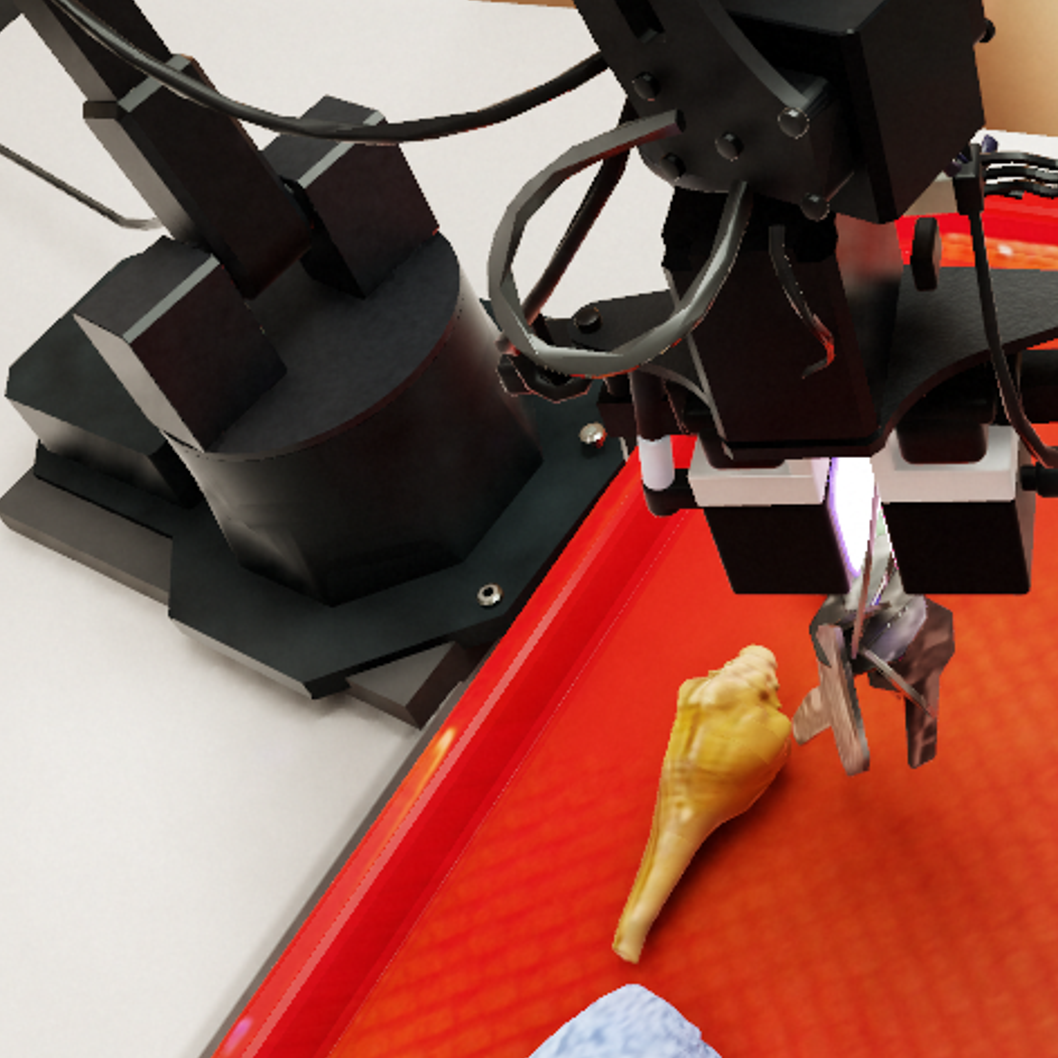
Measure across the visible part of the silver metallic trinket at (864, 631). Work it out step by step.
Real span ~ 3.3 cm
Endpoints: (811, 622), (954, 647)
Apparent span = sqrt((954 - 811)**2 + (647 - 622)**2) = 145 px
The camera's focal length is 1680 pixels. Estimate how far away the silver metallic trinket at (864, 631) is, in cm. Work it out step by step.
Depth = focal length * real span / apparent span = 1680 * 3.3 / 145 = 38.2 cm
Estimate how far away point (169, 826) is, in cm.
49.2
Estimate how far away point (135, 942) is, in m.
0.466
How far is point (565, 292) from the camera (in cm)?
60.9
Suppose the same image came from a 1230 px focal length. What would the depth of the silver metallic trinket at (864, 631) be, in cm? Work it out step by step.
Depth = focal length * real span / apparent span = 1230 * 3.3 / 145 = 28.0 cm
